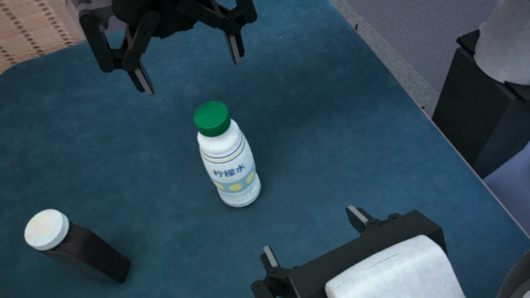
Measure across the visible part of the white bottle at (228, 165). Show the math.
Actual size ~ 6.3 cm
Opposite edges: (208, 173), (252, 157)
Size in pixels = sqrt((252 - 208)**2 + (173 - 157)**2) = 47 px
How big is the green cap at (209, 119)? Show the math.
Actual size ~ 4.1 cm
Opposite edges: (195, 124), (229, 113)
Size in pixels = sqrt((229 - 195)**2 + (124 - 113)**2) = 36 px
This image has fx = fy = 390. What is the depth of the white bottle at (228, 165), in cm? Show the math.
Distance from the camera = focal length * actual size / size in pixels = 390 * 6.3 / 47 = 52.3 cm
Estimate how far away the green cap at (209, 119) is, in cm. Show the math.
Distance from the camera = focal length * actual size / size in pixels = 390 * 4.1 / 36 = 44.4 cm
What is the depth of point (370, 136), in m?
0.634
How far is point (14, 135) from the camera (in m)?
0.741
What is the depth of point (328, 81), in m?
0.710
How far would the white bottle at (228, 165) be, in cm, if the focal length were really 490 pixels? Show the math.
Distance from the camera = focal length * actual size / size in pixels = 490 * 6.3 / 47 = 65.7 cm
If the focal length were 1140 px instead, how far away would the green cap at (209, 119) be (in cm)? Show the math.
Distance from the camera = focal length * actual size / size in pixels = 1140 * 4.1 / 36 = 129.8 cm
